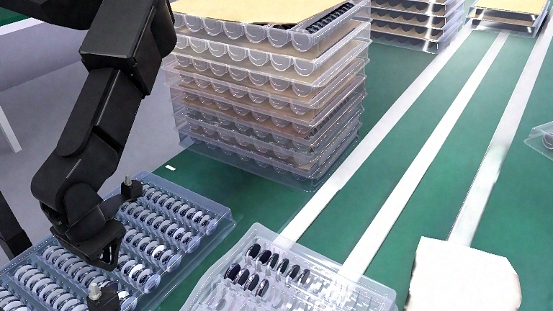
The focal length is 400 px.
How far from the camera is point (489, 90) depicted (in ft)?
4.251

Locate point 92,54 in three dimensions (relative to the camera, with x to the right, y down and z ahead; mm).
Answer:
(-267, -147, 588)

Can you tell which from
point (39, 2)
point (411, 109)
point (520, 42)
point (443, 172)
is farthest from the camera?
point (520, 42)

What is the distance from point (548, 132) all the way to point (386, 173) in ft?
1.427

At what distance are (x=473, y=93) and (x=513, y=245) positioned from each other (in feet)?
2.107

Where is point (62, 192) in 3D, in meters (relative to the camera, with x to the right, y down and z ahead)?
(-0.279, 0.048, 0.527)

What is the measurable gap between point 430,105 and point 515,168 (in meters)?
0.335

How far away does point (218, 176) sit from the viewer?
99.0cm

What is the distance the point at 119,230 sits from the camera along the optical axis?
1.974 ft

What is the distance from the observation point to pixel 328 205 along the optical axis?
0.890m

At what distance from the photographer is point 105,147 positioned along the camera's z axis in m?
0.574

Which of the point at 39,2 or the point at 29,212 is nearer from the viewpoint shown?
the point at 39,2

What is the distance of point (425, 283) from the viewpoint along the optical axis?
2.346 feet

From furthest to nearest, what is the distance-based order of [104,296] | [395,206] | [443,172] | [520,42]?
[520,42]
[443,172]
[395,206]
[104,296]

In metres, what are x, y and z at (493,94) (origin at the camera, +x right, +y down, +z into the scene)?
(0.682, -0.191, 1.271)

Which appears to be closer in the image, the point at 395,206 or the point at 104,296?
the point at 104,296

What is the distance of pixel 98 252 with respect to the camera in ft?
1.899

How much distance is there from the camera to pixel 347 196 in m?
0.911

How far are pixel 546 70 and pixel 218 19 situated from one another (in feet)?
3.945

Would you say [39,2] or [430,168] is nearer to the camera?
[39,2]

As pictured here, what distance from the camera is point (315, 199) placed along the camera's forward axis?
0.905 meters

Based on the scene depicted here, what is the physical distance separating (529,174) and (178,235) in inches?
31.85

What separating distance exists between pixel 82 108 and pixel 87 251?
20.3cm
